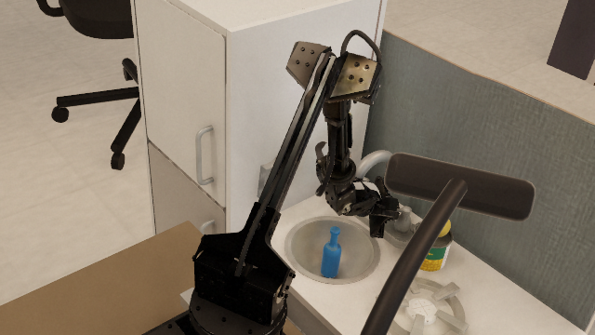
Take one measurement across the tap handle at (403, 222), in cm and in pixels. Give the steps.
Real size ≈ 4.8 cm
Edge pixels: (403, 206), (403, 233)
Size in pixels = 233 − 206 = 27 px
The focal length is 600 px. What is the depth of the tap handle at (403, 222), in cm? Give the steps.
Distance from the camera = focal length × real size ÷ size in pixels = 600 × 4.8 ÷ 27 = 106.7 cm
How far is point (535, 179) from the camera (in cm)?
88.9
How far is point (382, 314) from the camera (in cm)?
29.9
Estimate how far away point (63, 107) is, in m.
2.124
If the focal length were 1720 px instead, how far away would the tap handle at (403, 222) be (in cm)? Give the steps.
Distance from the camera = focal length × real size ÷ size in pixels = 1720 × 4.8 ÷ 27 = 305.8 cm
